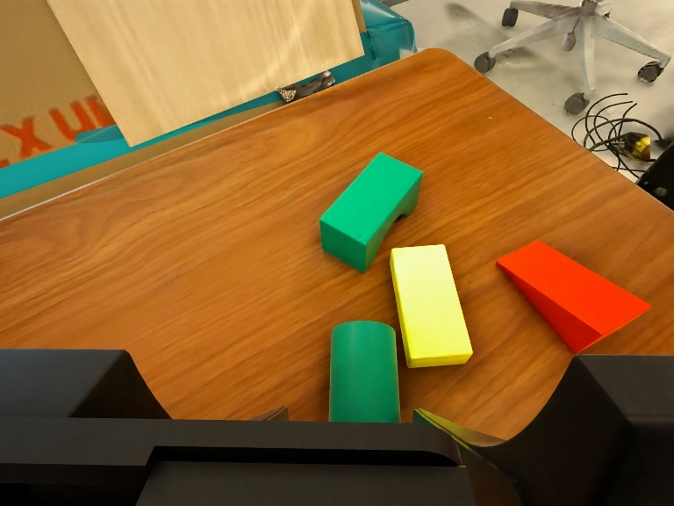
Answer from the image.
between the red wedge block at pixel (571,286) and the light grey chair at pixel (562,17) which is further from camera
The light grey chair, by depth.

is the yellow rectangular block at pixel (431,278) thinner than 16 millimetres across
No.

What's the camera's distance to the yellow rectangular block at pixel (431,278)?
204 millimetres.

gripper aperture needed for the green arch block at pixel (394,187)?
About 31 millimetres across.

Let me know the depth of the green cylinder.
About 161 millimetres from the camera.

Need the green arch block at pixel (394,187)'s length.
I make the green arch block at pixel (394,187) about 65 millimetres.

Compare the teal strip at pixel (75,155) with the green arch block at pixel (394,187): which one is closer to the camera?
Looks like the green arch block.

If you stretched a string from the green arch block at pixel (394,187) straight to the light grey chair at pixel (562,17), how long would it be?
My estimate is 1643 millimetres.

